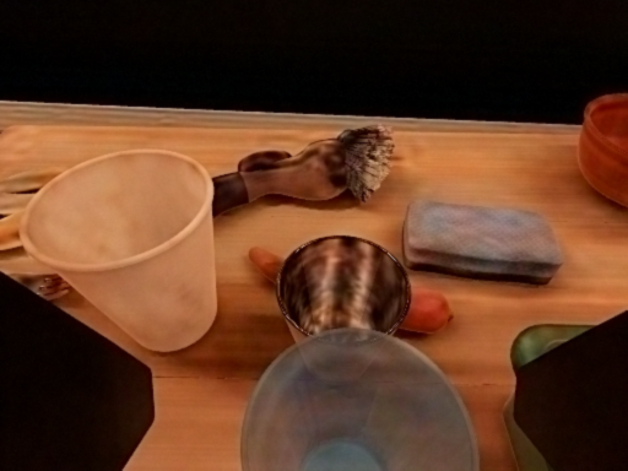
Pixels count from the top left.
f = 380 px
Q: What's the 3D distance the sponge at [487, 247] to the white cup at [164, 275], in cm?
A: around 22.5 cm
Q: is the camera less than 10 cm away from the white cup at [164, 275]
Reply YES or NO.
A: NO
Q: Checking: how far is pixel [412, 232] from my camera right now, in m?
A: around 0.294 m
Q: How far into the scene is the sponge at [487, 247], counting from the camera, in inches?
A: around 11.1 in
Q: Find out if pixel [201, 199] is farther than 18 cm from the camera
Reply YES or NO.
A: YES
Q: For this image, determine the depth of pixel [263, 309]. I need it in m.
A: around 0.276 m
